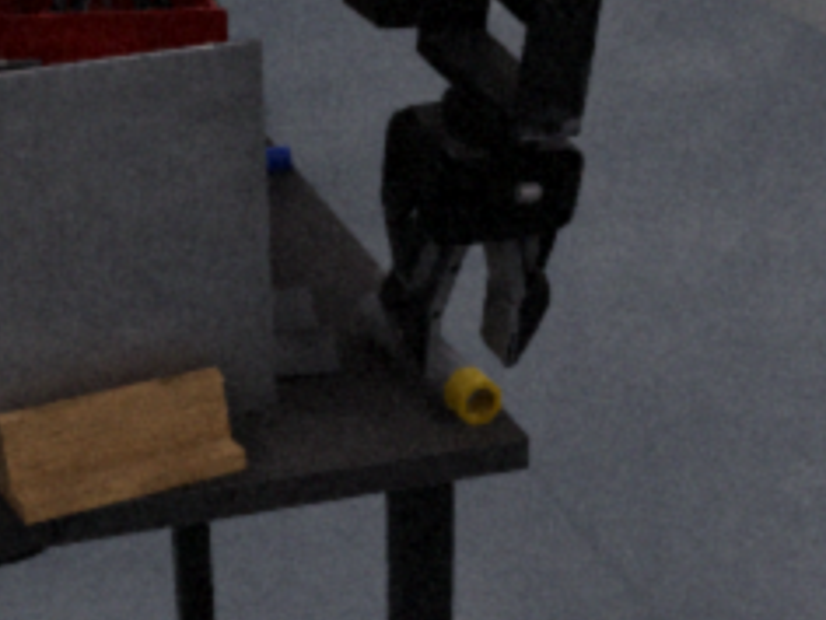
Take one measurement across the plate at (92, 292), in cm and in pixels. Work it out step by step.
Actual size ~ 15.7 cm
Opposite edges: (69, 63), (112, 388)
Apparent size = sqrt((112 - 69)**2 + (388 - 63)**2) = 328 px
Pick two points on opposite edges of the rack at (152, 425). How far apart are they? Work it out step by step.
Actual size ~ 5.2 cm
Opposite edges: (98, 392), (125, 500)
Apparent size = sqrt((125 - 98)**2 + (500 - 392)**2) = 111 px
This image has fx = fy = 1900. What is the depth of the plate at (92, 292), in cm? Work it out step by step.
Depth = focal length * actual size / apparent size = 1900 * 15.7 / 328 = 90.9 cm
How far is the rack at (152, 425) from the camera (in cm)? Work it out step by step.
Depth = focal length * actual size / apparent size = 1900 * 5.2 / 111 = 89.0 cm
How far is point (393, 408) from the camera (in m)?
0.988
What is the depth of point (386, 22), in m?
0.935
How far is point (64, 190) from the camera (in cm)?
85.3
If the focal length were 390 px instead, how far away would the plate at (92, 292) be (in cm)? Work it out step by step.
Depth = focal length * actual size / apparent size = 390 * 15.7 / 328 = 18.7 cm
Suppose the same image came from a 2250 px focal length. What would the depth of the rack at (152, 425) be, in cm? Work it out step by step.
Depth = focal length * actual size / apparent size = 2250 * 5.2 / 111 = 105.4 cm
